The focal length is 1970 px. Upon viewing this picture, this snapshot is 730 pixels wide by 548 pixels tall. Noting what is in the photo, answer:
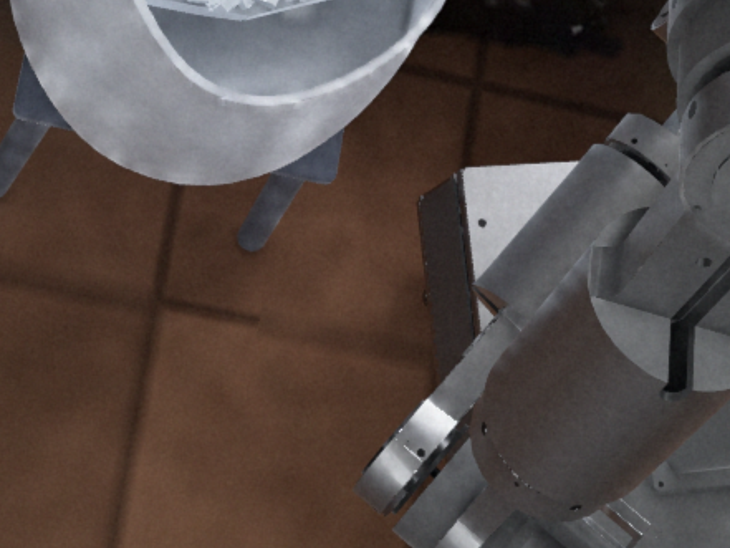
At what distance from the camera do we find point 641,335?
2.973 feet

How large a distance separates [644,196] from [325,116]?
737mm

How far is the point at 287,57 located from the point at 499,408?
3.269ft

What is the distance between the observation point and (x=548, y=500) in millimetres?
1023

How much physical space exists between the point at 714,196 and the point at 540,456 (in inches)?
8.28

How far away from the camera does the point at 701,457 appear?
1.99m

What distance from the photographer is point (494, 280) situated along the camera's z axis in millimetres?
1144

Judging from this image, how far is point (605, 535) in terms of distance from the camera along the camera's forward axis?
1.13 metres

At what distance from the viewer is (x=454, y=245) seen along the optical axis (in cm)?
210.6

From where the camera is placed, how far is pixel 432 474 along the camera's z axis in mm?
1145

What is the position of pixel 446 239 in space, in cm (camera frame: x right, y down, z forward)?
(8.8, -3.8, 213.2)

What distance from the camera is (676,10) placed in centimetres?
85.0

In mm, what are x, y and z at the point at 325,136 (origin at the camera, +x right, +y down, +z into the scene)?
(-38, -133, 1901)

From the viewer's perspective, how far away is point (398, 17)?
1.99 metres

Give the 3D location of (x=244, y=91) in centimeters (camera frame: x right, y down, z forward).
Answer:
(-11.9, -17.9, 193.1)
